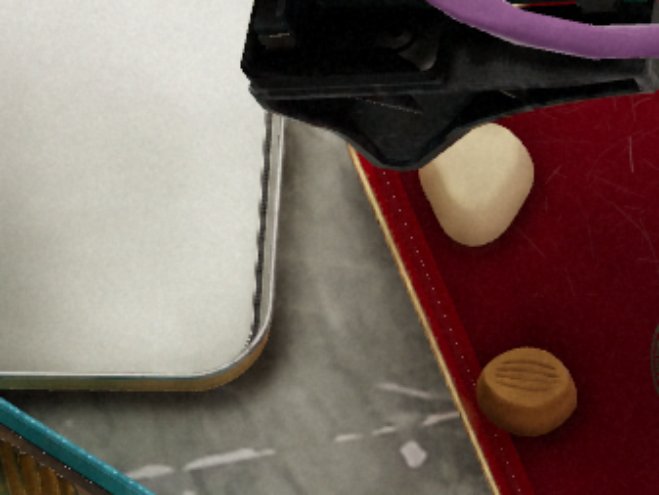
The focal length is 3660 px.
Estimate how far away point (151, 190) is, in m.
1.023
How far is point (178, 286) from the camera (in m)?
1.008
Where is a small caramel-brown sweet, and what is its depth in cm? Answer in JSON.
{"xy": [509, 380], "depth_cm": 97.7}
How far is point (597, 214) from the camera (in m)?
1.019
